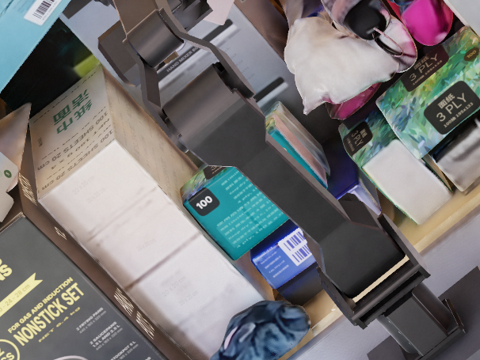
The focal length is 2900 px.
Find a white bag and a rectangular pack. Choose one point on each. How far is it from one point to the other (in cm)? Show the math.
White bag: at (326, 77), depth ≈ 321.2 cm
Rectangular pack: at (409, 193), depth ≈ 320.8 cm
Difference in the image plane ≈ 15.8 cm
Depth difference = 321.2 − 320.8 = 0.4 cm
Total distance = √(difference in the image plane² + depth difference²) = √(15.8² + 0.4²) = 15.8 cm
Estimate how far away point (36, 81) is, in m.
3.395
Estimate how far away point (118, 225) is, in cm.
321.7
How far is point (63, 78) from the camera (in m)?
3.397
